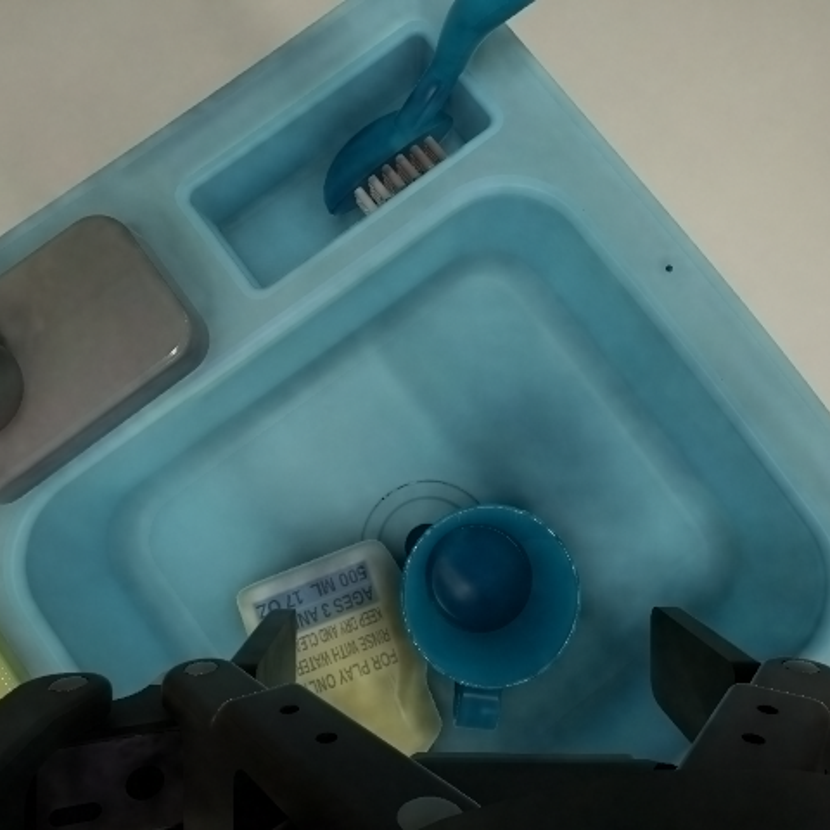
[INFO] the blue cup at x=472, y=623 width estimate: 2 inches
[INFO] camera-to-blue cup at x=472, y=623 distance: 10 inches
